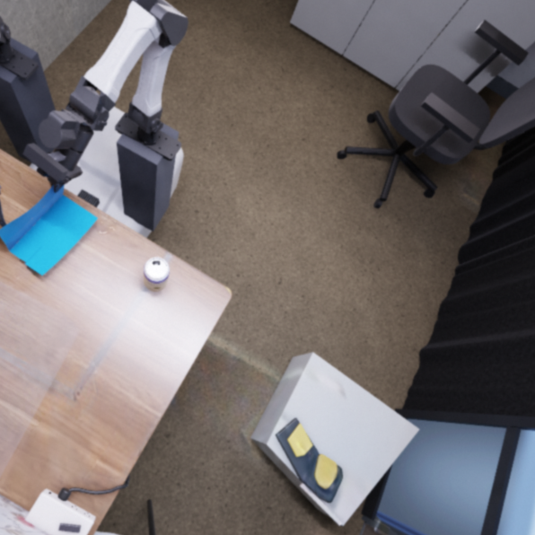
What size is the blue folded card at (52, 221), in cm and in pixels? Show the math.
Actual size ≈ 21.4 cm
Endpoints: (17, 256), (73, 201)
Size in the image = √((73 − 17)² + (256 − 201)²) = 78 px
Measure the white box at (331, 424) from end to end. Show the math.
Actual size ≈ 52.0 cm
Endpoints: (289, 479), (361, 387)
Size in the image = √((361 − 289)² + (479 − 387)²) = 117 px
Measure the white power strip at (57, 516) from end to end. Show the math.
Actual size ≈ 13.8 cm
Endpoints: (34, 503), (87, 533)
Size in the image = √((87 − 34)² + (533 − 503)²) = 61 px
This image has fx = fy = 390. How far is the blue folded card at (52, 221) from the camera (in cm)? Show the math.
Distance = focal length × actual size ÷ size in the image = 390 × 21.4 ÷ 78 = 107.0 cm
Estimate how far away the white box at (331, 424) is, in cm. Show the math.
Distance = focal length × actual size ÷ size in the image = 390 × 52.0 ÷ 117 = 173.3 cm
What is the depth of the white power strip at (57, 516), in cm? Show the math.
Distance = focal length × actual size ÷ size in the image = 390 × 13.8 ÷ 61 = 88.2 cm
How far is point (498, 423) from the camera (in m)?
1.413
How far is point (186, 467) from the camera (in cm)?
178.1
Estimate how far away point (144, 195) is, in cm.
140.0
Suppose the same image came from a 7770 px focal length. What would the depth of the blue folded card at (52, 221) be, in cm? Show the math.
Distance = focal length × actual size ÷ size in the image = 7770 × 21.4 ÷ 78 = 2131.8 cm
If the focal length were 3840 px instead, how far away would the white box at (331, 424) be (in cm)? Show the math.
Distance = focal length × actual size ÷ size in the image = 3840 × 52.0 ÷ 117 = 1706.7 cm
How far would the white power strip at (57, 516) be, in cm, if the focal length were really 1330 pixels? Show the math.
Distance = focal length × actual size ÷ size in the image = 1330 × 13.8 ÷ 61 = 300.9 cm
